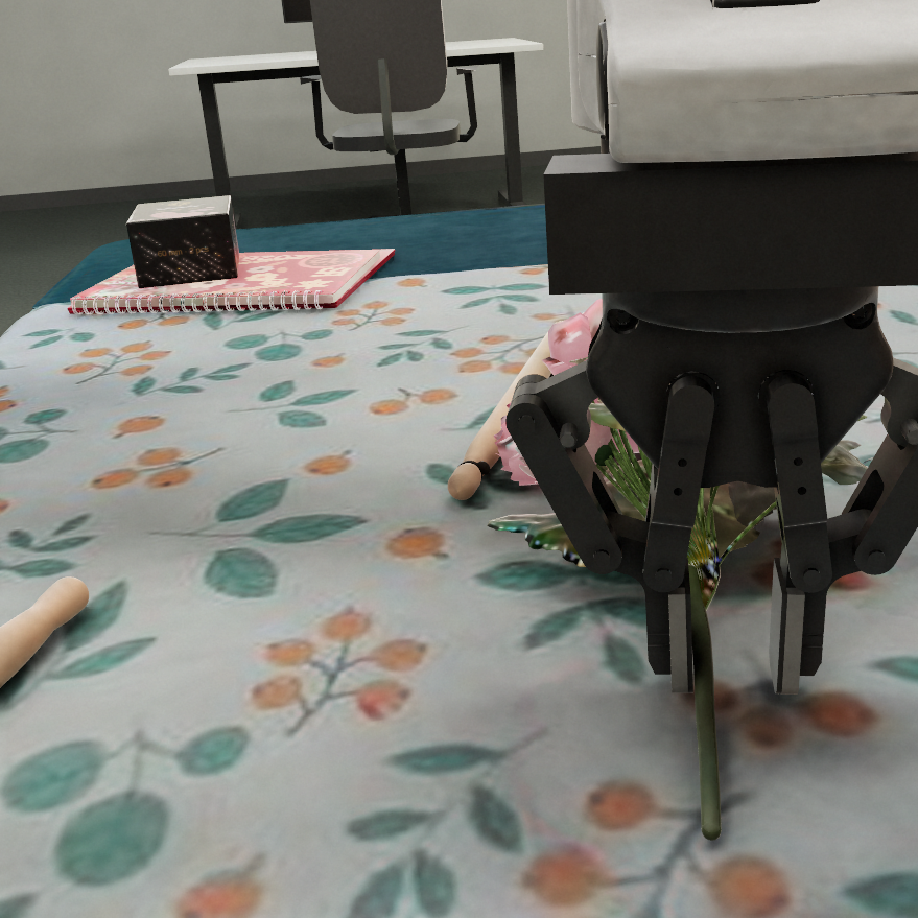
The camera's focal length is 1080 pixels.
From the image, the width of the small black box is estimated at 8 cm.
The camera sees the wooden stick at <29, 627> at a depth of 38 cm.
The distance from the red spiral-bound booklet at <284, 279> to the wooden stick at <29, 627> is 49 cm.
The camera is separated from the red spiral-bound booklet by 85 cm.
